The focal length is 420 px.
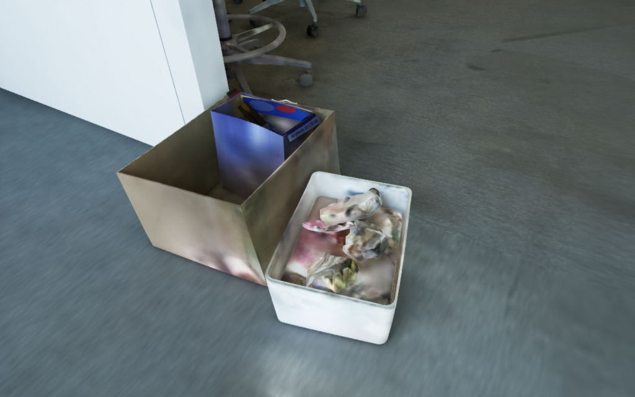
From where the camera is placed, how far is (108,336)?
0.958 metres

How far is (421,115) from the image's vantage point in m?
1.648

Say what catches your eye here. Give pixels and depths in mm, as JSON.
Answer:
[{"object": "white rectangular bin", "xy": [344, 272], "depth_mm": 858}, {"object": "grey chair", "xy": [233, 59], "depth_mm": 1526}]

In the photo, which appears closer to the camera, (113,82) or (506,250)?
(506,250)

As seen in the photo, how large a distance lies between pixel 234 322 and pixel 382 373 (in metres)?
0.354

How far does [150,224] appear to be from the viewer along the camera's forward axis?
43.21 inches

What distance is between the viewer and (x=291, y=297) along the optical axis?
879 mm

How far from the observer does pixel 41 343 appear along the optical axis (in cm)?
94.9

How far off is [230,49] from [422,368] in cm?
142.0

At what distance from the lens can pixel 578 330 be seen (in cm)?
92.9

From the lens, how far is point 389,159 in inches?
56.52

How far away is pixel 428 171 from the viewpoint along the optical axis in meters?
1.377

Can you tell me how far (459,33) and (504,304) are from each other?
177.1cm

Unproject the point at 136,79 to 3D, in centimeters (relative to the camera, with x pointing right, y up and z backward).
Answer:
(-58.9, 38.5, -135.5)

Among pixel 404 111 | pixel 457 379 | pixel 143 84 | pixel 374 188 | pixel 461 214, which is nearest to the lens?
pixel 457 379

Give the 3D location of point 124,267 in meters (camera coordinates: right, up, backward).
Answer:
(-0.512, -0.184, -1.111)

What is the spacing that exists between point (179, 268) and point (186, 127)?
0.395 metres

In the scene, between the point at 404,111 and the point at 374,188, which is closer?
the point at 374,188
